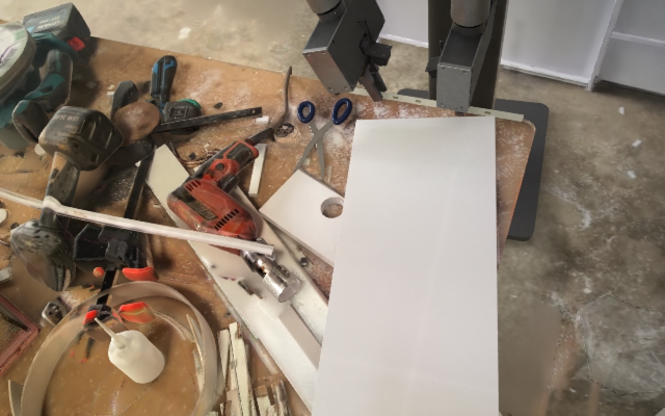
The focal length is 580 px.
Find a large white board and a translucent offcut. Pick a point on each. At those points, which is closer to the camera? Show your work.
Large white board: at (435, 243), depth ≈ 71.8 cm
Translucent offcut: at (605, 319), depth ≈ 148.2 cm
Comparison: 71.8 < 148.2
Closer: large white board
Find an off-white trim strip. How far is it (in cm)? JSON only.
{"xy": [504, 113], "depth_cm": 87.4}
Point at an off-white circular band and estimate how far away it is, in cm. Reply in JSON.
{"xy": [31, 403], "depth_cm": 74.8}
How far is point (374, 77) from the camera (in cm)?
91.8
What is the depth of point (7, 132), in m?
0.970
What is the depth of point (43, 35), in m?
1.031
